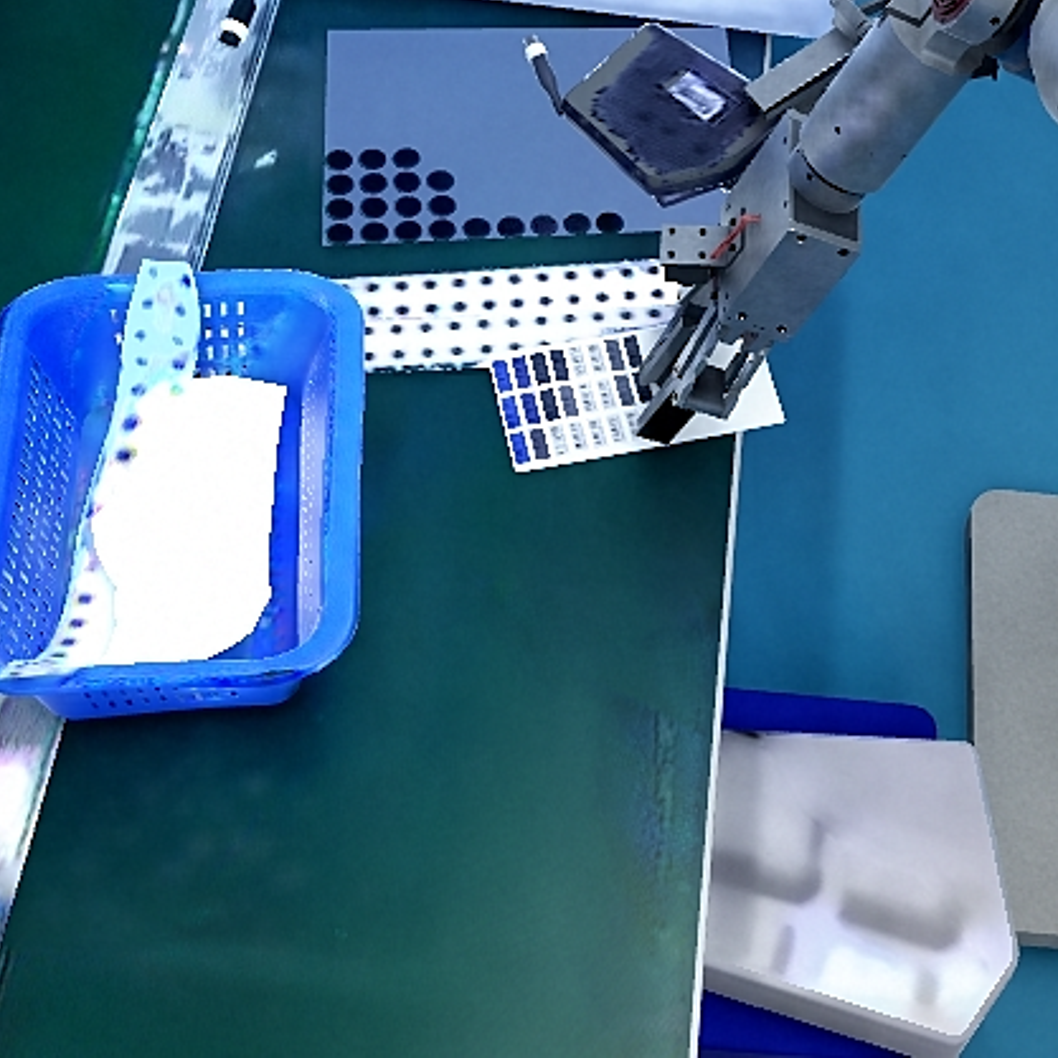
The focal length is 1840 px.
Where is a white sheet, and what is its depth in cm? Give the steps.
Location: (206, 508)
Endpoints: (96, 515), (268, 527)
Size in pixels = sqrt((268 - 96)**2 + (527 - 515)**2) = 172 px
True size ~ 9.0 cm
Distance = focal length * true size / size in pixels = 1840 * 9.0 / 172 = 96.3 cm
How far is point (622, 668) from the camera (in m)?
0.985
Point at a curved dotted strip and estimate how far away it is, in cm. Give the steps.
Location: (148, 374)
Endpoints: (49, 674), (190, 271)
Size in pixels = sqrt((190 - 49)**2 + (674 - 271)**2) = 427 px
True size ~ 22.6 cm
Distance = focal length * true size / size in pixels = 1840 * 22.6 / 427 = 97.4 cm
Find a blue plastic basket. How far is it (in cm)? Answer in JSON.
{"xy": [82, 353], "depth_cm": 100.8}
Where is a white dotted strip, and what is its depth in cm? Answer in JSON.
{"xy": [452, 331], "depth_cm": 109.6}
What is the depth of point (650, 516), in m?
1.040
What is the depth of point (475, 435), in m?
1.059
